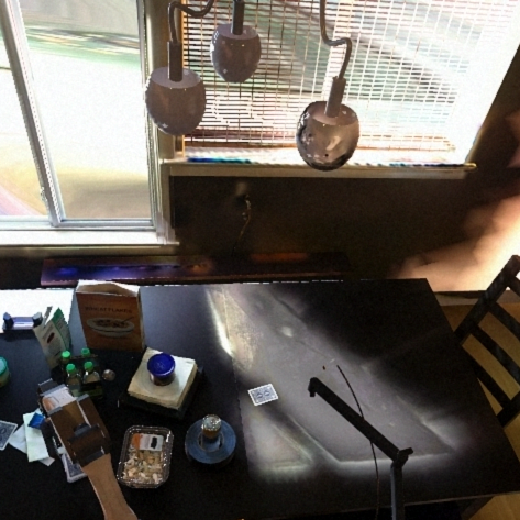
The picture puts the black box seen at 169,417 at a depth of 5 feet.
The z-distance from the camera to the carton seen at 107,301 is 5 feet.
